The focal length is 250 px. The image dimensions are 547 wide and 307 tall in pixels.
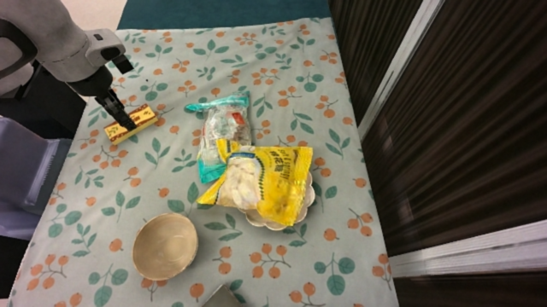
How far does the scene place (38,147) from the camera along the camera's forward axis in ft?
2.447

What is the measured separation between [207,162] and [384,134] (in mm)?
661

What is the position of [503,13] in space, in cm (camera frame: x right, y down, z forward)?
(39.3, -24.0, 43.3)

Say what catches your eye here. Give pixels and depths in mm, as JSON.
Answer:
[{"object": "yellow snack bag", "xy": [260, 182], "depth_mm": 503}, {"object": "beige bowl", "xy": [162, 248], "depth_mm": 507}]

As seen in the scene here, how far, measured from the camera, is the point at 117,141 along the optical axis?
626 millimetres

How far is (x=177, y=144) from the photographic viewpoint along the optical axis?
62.7cm

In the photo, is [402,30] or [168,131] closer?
[168,131]

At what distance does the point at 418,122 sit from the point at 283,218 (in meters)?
0.484

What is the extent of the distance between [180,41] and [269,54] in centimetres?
29.1

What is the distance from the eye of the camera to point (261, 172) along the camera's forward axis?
517 millimetres

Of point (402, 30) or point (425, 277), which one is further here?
point (402, 30)

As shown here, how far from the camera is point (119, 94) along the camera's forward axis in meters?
0.709

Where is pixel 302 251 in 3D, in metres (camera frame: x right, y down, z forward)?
(0.059, 0.194, 0.504)

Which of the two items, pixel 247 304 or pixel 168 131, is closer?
pixel 247 304

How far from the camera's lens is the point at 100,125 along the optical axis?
0.660 meters

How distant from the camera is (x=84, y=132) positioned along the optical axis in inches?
25.64

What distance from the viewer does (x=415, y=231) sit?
724 millimetres

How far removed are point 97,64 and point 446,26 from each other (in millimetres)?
735
